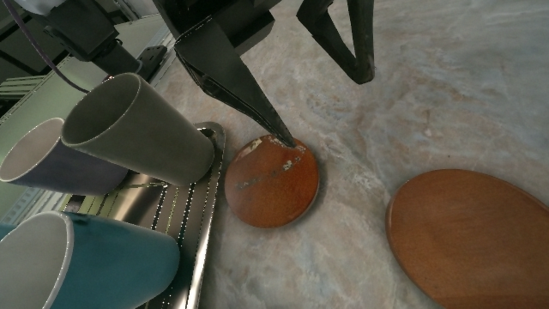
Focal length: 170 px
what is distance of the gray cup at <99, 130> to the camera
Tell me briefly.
Its depth is about 17.4 centimetres.
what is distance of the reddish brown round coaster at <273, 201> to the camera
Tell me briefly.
Its depth is about 17.8 centimetres.
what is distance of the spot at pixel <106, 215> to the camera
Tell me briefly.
Its depth is about 24.1 centimetres.
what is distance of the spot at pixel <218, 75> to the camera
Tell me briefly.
Its depth is about 7.7 centimetres.
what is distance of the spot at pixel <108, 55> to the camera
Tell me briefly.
Its depth is about 32.4 centimetres.
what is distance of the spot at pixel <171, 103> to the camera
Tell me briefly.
Its depth is about 32.4 centimetres.
